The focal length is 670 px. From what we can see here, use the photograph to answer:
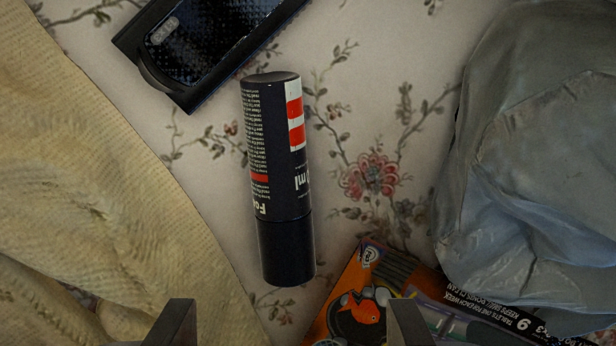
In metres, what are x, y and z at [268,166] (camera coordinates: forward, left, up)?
(0.379, 0.023, 0.004)

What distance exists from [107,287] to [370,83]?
0.635 ft

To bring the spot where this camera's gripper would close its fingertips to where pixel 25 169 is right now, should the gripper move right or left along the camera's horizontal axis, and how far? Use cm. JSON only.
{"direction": "left", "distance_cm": 13.8}

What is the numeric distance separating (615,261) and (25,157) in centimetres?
30.8

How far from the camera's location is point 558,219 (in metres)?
0.329

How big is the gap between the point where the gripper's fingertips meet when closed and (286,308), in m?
0.268

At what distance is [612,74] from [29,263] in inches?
11.68

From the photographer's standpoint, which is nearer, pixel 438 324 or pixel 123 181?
pixel 123 181

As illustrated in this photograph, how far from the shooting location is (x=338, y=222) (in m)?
0.425

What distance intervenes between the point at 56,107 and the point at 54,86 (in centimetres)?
1.4

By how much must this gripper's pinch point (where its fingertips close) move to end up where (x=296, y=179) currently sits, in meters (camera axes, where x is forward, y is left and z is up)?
(0.204, 0.003, 0.039)

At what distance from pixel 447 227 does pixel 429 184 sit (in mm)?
38

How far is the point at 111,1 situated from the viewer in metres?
0.370

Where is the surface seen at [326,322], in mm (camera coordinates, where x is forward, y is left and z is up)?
(425, -11, -95)

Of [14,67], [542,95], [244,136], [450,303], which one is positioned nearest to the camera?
[542,95]

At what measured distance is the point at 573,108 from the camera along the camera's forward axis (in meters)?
0.289

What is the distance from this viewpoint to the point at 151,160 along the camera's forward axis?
39.2cm

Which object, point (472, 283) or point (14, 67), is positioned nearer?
point (14, 67)

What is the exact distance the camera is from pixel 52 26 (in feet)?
1.194

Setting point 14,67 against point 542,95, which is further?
point 14,67

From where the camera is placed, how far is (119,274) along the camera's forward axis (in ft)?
1.243

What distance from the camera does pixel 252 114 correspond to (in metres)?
0.372

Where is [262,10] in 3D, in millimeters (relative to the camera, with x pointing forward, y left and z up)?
(368, 25, 89)

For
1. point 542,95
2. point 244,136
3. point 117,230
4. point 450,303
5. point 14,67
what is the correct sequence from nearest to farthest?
point 542,95 → point 14,67 → point 117,230 → point 244,136 → point 450,303

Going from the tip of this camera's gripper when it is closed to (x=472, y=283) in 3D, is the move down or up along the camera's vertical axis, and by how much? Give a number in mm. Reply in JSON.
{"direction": "down", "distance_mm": 27}

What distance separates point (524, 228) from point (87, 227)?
0.248 metres

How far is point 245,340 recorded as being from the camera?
1.419 feet
